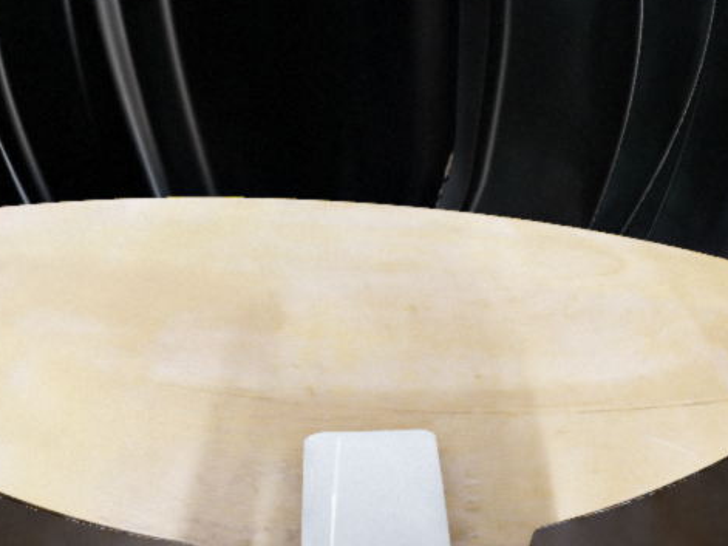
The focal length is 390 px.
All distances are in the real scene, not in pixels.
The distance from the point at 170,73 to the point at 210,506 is 0.25m.
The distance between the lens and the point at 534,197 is 0.26m.
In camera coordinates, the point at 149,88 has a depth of 0.22m.
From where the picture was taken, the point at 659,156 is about 0.26m away.
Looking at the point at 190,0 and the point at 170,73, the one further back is the point at 170,73.
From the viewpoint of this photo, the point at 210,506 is 0.11m away.
